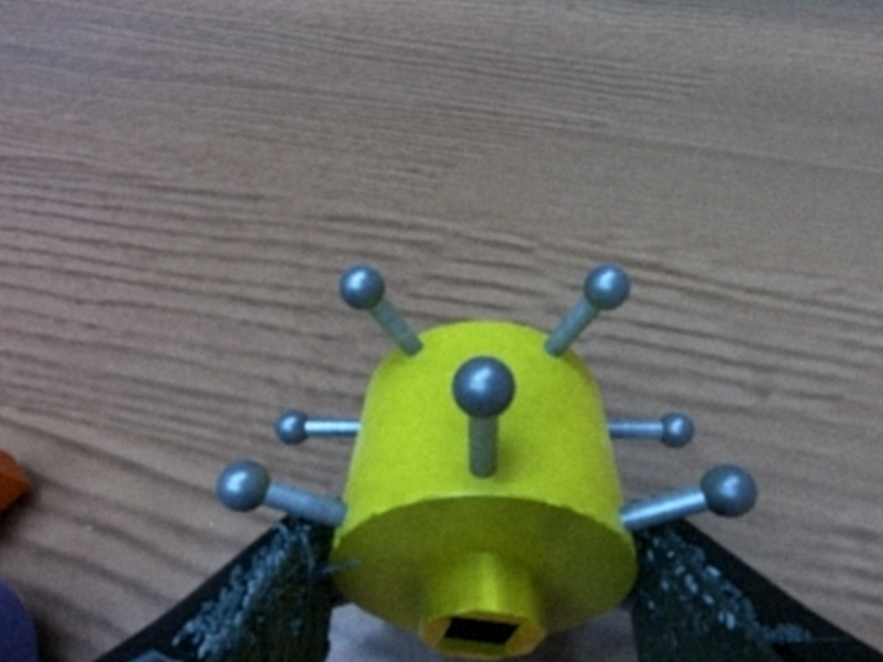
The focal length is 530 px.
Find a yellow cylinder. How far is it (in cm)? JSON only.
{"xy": [458, 502], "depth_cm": 6.5}
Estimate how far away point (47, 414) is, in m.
0.16
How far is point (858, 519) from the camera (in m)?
0.14
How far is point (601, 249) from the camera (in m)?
0.20
